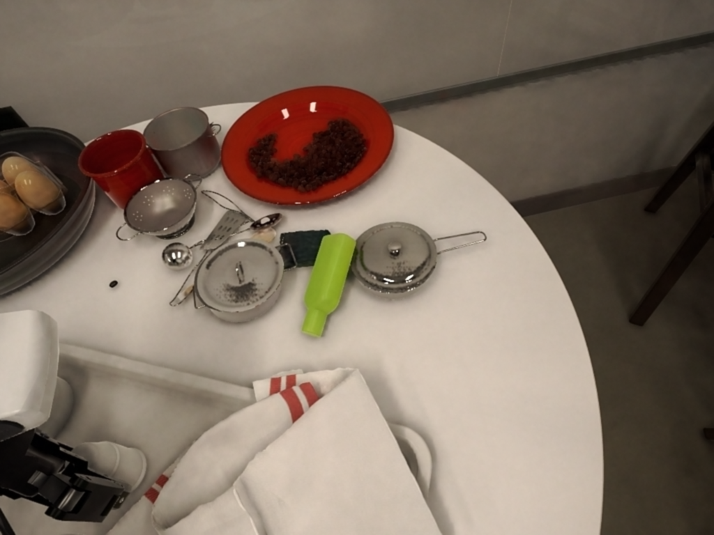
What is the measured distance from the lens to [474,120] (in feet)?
3.484

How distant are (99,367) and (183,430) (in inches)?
4.88

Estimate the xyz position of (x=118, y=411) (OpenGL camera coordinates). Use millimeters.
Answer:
(-250, -151, -446)

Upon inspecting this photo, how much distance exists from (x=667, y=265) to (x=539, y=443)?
0.889 metres

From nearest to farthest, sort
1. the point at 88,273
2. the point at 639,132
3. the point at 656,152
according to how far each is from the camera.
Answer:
the point at 88,273, the point at 639,132, the point at 656,152

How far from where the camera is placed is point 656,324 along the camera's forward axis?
1192 millimetres

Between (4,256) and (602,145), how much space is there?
55.19 inches

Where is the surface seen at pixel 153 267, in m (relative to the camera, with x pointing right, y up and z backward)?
(-0.266, 0.000, -0.554)

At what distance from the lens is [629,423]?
3.471 feet

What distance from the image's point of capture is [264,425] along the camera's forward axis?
14.59 inches

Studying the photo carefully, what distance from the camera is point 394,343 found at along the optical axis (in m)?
0.463

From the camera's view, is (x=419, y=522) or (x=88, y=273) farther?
(x=88, y=273)

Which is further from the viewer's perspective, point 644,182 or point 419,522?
point 644,182

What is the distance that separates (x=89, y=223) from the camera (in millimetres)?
612

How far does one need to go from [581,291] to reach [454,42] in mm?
815

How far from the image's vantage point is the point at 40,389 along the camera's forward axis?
217 millimetres

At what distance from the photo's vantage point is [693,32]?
976 millimetres
